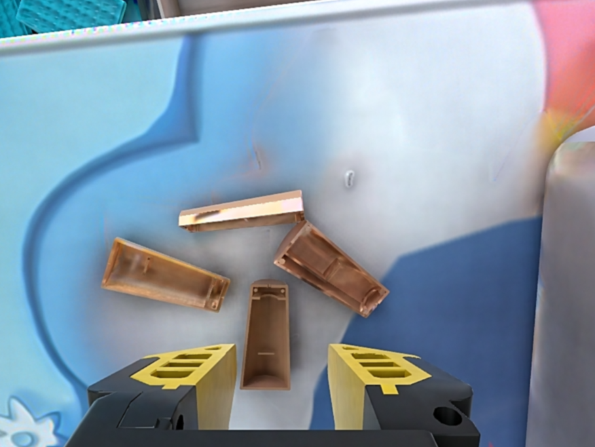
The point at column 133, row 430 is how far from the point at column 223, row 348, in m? 0.070
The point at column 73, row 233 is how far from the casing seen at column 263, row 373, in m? 0.102
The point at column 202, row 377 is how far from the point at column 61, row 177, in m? 0.105
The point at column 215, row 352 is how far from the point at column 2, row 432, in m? 0.130
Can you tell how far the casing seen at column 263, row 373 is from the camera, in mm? 189
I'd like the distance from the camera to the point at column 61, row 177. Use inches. 6.4
